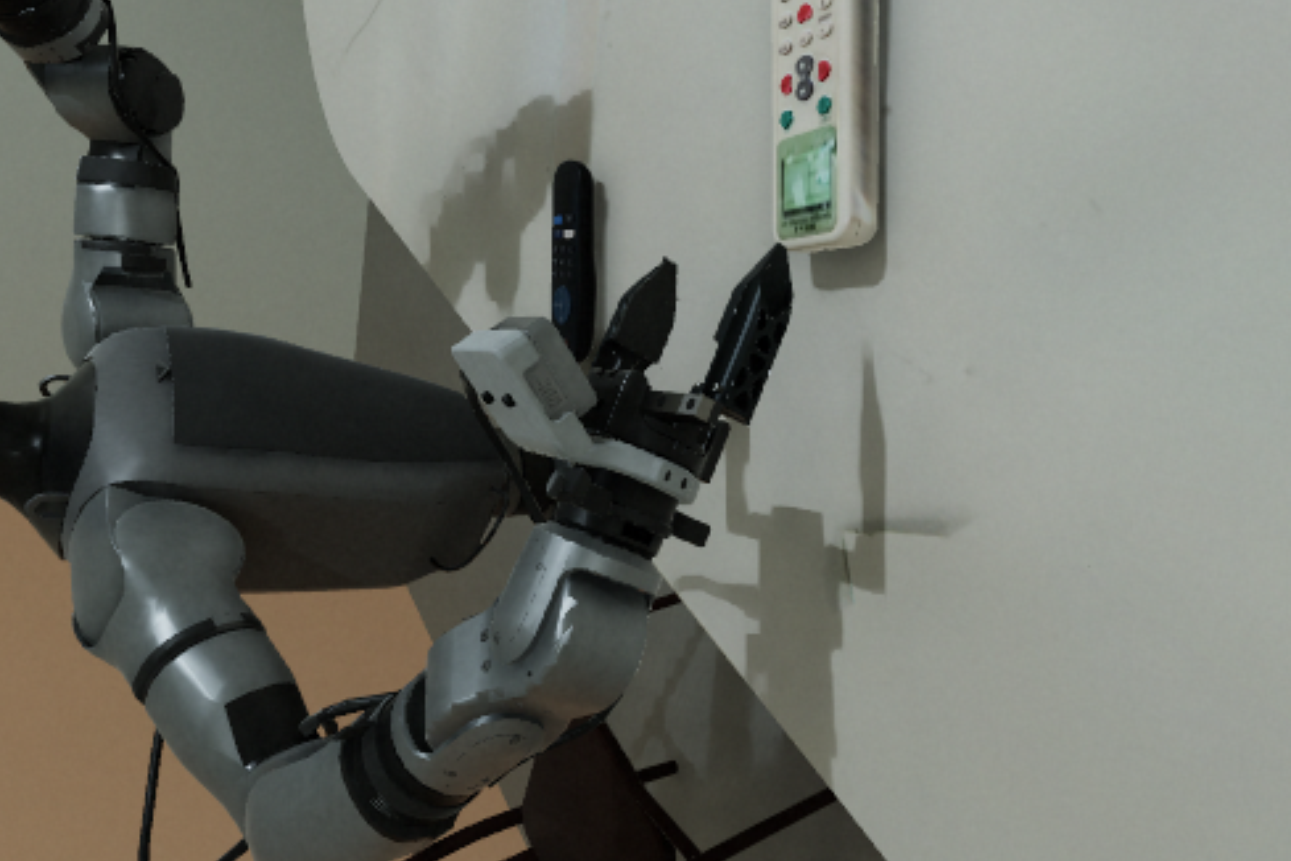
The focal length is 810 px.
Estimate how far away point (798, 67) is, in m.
0.367
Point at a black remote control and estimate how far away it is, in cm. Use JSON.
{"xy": [579, 312], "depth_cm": 55.9}
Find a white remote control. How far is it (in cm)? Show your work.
Pixel: (825, 77)
Endpoints: (774, 93), (879, 93)
Size in pixels = 879 - 774 = 105 px
Physical size ≈ 5.0 cm
Depth = focal length · physical size / size in pixels = 810 · 5.0 / 105 = 38.6 cm
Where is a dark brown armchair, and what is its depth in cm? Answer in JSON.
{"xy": [629, 846], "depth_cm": 133.2}
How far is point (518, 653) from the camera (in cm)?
32.1
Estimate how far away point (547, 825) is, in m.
1.578
